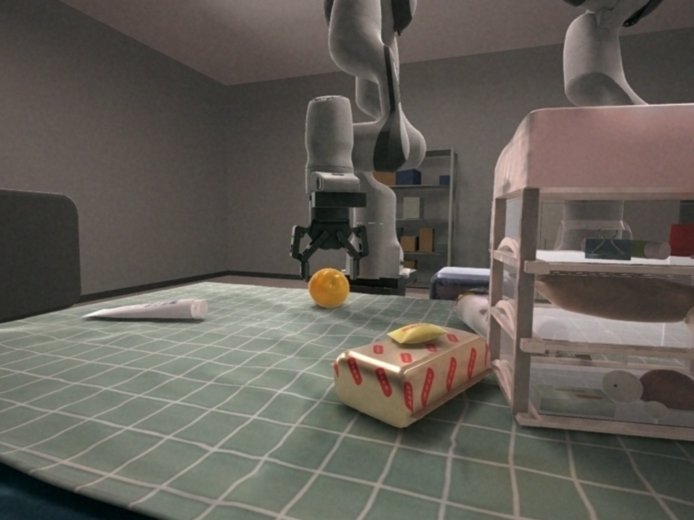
Tell me which of the gold snack package seen at (x=414, y=378) and the white toothpaste tube seen at (x=175, y=310) sits nearer to the lens.
the gold snack package
depth check: point (x=228, y=492) beyond point (x=320, y=223)? Write 1 for yes and 0 for no.
0
the depth at point (x=39, y=371)?
418 mm
please estimate depth for point (x=520, y=274)
310 mm
Tell me by how much point (x=140, y=430) is farther from the camera than point (x=435, y=492).
67 mm
What's the depth of point (x=117, y=333) in this frame?
559 mm
Any idea how far the white toothpaste tube seen at (x=175, y=310) is from the gold snack package seen at (x=414, y=378)?
457 mm
